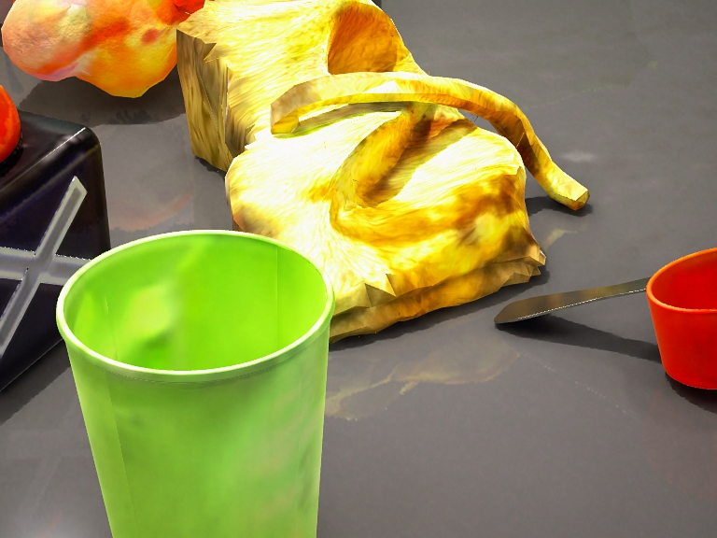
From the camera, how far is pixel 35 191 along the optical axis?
853 mm

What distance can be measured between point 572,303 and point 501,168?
0.068m

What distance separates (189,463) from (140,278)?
8.0 cm

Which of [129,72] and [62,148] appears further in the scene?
[129,72]

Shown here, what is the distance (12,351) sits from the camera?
86.2 centimetres

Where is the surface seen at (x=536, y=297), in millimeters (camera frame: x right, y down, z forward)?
(72, 11, 895)

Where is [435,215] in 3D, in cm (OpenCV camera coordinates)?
(3.1, -2.1, 89.0)

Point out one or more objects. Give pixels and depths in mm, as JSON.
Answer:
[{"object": "green cup", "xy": [205, 433], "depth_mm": 681}, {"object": "yellow bag", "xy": [410, 176], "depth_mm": 923}]

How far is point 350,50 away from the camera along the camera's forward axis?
38.43 inches

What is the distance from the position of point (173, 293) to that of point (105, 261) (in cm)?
3.0

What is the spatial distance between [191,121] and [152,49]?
0.178ft

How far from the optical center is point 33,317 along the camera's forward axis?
2.853 feet

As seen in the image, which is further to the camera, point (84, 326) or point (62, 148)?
point (62, 148)

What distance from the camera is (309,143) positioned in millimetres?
902

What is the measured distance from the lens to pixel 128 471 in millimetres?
699

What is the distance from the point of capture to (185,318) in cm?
75.2

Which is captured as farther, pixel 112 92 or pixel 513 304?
pixel 112 92

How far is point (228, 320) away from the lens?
753 mm
